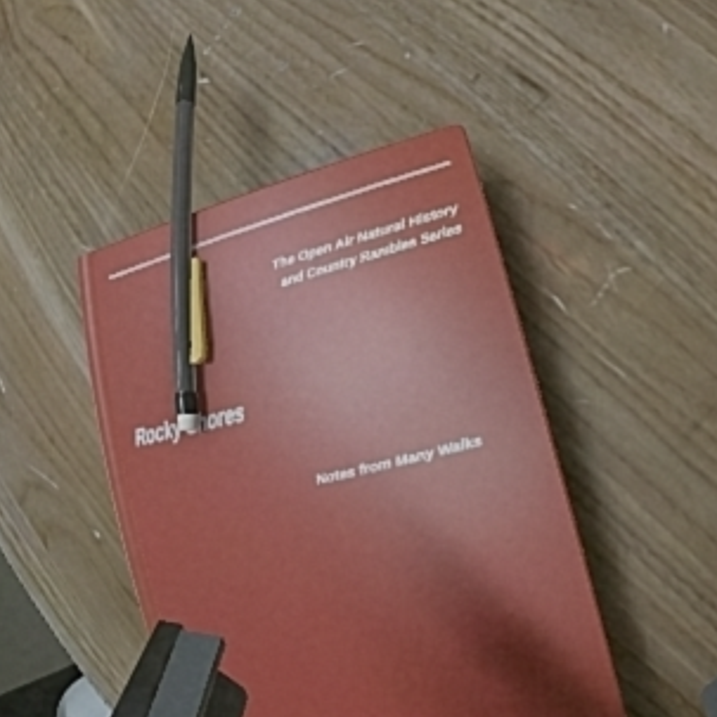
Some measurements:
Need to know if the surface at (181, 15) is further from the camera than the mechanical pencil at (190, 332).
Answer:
Yes.
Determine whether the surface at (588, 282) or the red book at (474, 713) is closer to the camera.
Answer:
The red book at (474, 713).
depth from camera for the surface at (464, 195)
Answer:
About 20.1 centimetres.
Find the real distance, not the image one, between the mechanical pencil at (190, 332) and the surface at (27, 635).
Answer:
About 154.0 centimetres.
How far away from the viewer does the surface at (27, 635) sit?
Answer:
About 137.6 centimetres.
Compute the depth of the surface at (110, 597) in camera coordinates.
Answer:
About 27.6 centimetres.
